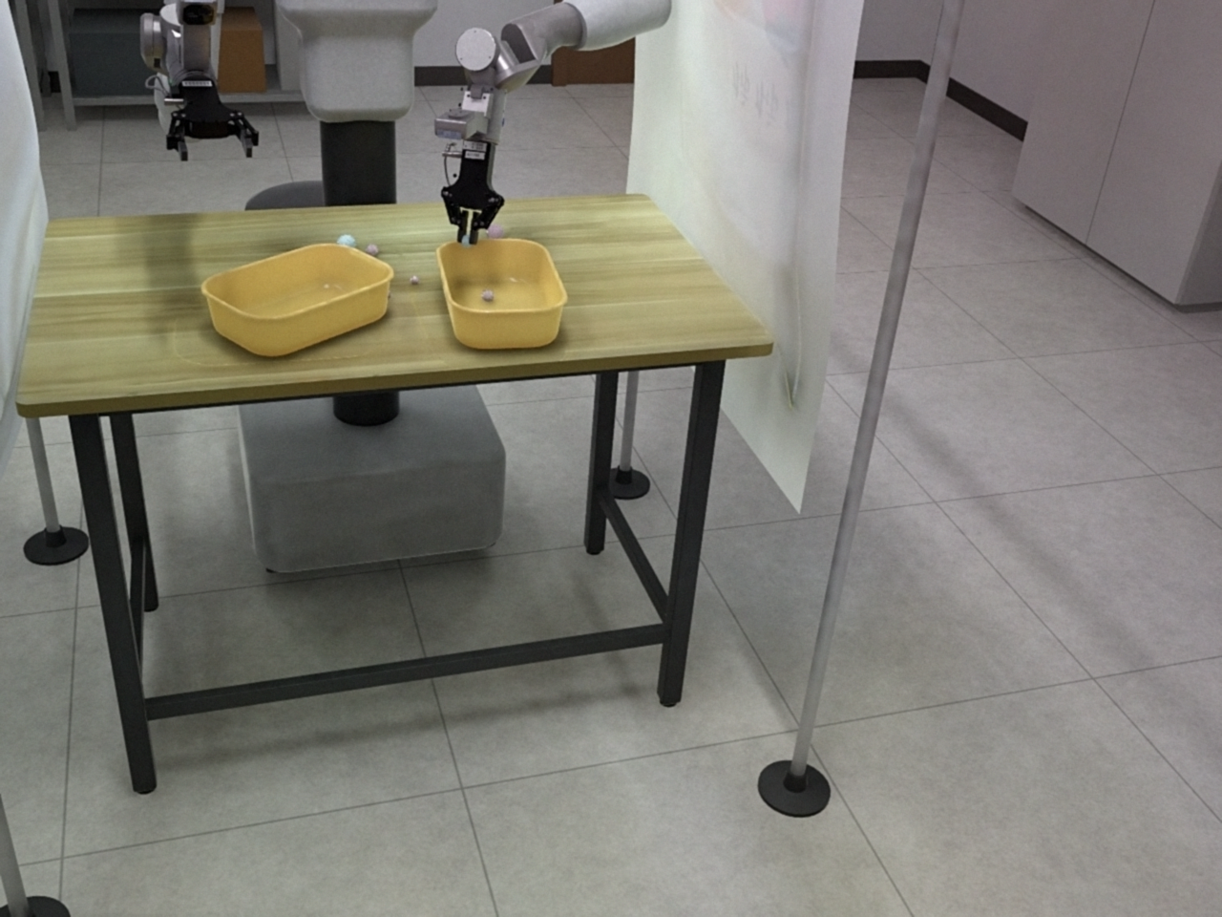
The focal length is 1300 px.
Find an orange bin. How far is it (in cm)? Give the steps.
Pixel: (495, 266)
Opposite edges: (444, 295), (565, 290)
Size in pixels = √((565 − 444)² + (295 − 290)²) = 121 px
Actual size ≈ 16.8 cm
Depth = focal length × actual size ÷ size in pixels = 1300 × 16.8 ÷ 121 = 180.5 cm
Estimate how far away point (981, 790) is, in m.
2.17
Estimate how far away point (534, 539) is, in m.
2.69
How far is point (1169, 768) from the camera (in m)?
2.25
